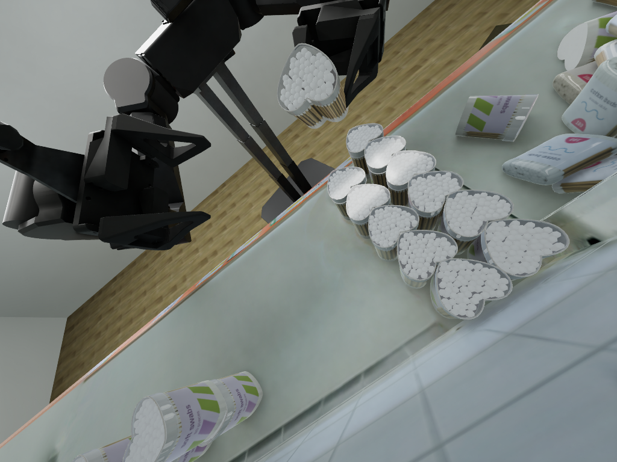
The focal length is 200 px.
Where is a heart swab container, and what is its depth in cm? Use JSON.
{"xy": [331, 110], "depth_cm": 21.8}
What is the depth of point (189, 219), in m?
0.184
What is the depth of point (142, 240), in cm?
19.5
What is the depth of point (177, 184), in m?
0.528
